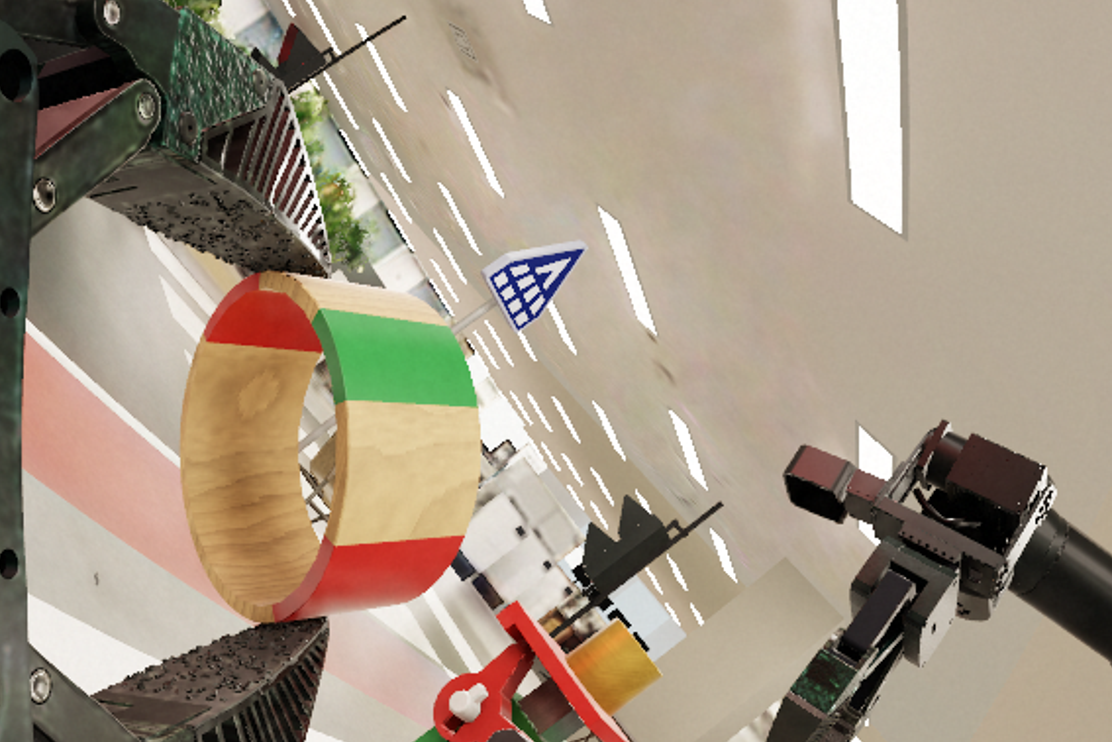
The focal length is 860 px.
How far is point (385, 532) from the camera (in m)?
0.159
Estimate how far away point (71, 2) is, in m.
0.084
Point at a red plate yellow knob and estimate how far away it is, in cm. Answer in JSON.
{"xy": [559, 711], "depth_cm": 25.0}
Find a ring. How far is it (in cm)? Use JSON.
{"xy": [375, 564], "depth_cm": 16.1}
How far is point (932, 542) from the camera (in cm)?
52.9
